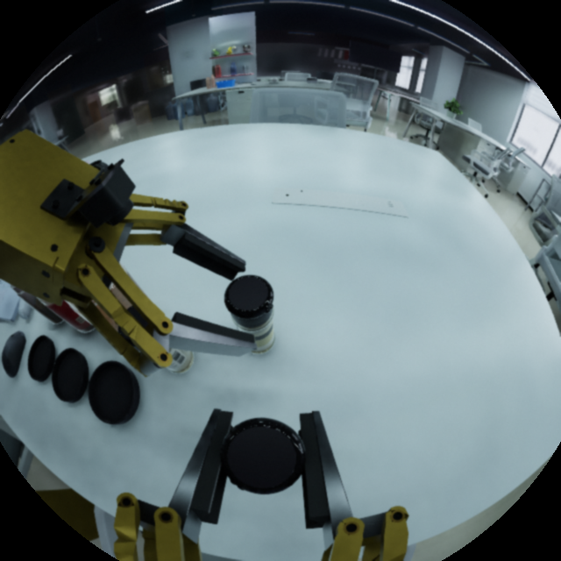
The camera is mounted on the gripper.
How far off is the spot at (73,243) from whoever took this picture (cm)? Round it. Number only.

7

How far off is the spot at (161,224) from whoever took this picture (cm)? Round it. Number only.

17

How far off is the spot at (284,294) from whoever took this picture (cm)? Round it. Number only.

30

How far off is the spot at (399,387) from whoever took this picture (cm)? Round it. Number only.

23

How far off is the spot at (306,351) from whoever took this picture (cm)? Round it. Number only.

26

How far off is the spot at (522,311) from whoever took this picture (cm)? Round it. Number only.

27

